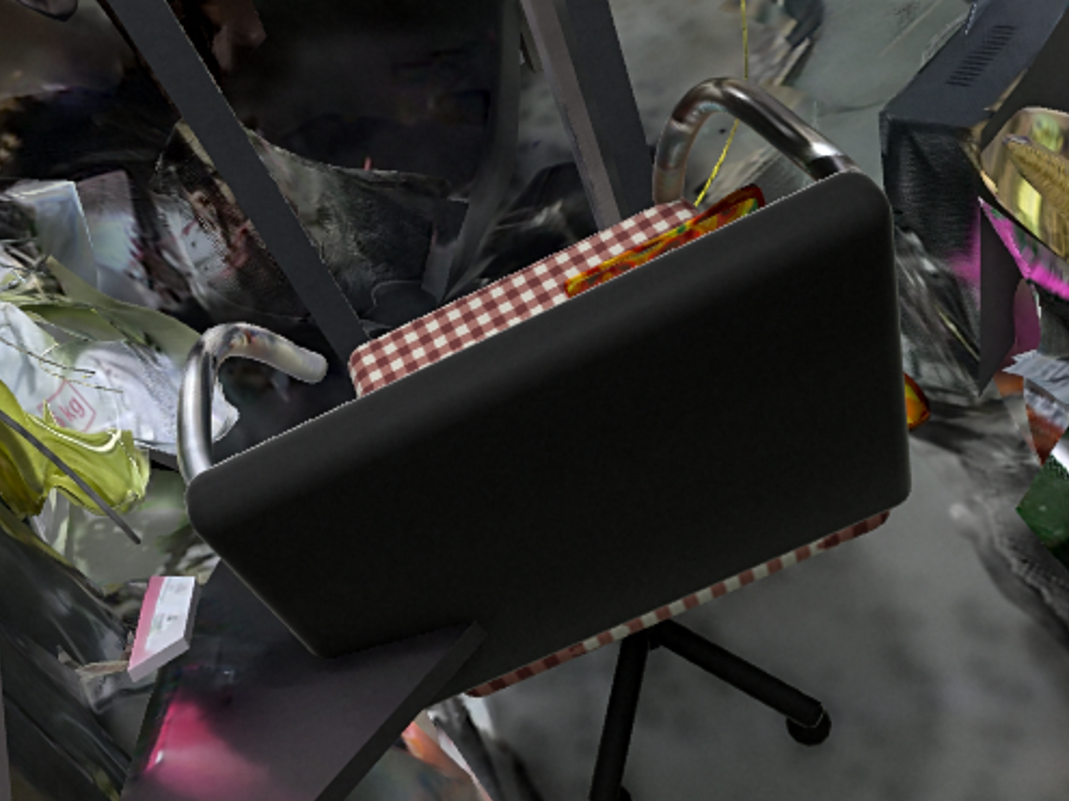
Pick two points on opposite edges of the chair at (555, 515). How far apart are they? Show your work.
Real size ≈ 36.9 cm
Opposite edges: (303, 643), (902, 342)
Size in the image = √((902 − 303)² + (643 − 342)²) = 670 px
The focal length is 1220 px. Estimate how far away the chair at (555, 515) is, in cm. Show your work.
Distance = focal length × real size ÷ size in the image = 1220 × 36.9 ÷ 670 = 67.2 cm
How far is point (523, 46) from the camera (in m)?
2.045
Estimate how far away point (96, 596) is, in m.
1.486
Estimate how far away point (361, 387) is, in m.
1.109
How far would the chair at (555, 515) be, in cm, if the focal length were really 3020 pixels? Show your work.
Distance = focal length × real size ÷ size in the image = 3020 × 36.9 ÷ 670 = 166.3 cm
